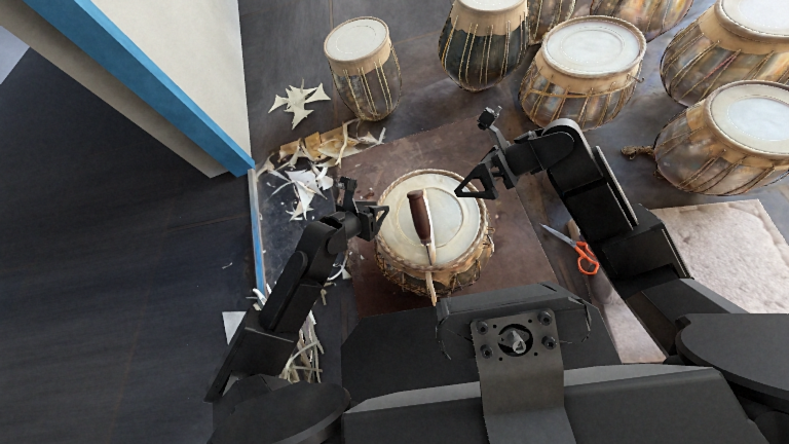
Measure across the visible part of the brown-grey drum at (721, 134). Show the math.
True size ≈ 30.1 cm
Edges: (721, 86), (721, 196)
Size in pixels = 196 − 86 = 110 px
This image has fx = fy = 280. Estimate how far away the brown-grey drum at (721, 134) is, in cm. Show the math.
Distance from the camera = focal length × true size ÷ size in pixels = 280 × 30.1 ÷ 110 = 76.6 cm
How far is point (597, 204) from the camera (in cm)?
44.8
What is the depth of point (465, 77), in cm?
113.2
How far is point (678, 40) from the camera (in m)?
0.922
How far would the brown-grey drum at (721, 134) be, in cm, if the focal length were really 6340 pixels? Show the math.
Distance from the camera = focal length × true size ÷ size in pixels = 6340 × 30.1 ÷ 110 = 1734.9 cm
